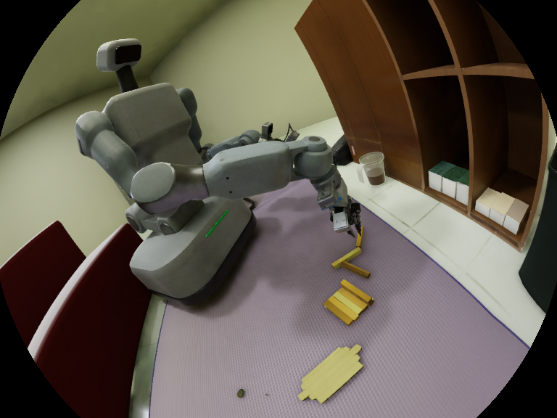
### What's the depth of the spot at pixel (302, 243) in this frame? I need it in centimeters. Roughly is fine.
About 76 cm.

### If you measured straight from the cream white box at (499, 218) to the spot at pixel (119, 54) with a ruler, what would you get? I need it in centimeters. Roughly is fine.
Around 128 cm.

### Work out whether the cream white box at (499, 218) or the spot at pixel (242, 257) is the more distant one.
The spot at pixel (242, 257) is further.

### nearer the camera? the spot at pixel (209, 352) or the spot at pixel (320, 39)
the spot at pixel (209, 352)

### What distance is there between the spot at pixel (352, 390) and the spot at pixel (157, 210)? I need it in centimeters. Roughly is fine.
It comes to 54 cm.

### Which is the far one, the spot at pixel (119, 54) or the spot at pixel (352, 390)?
The more distant is the spot at pixel (119, 54).

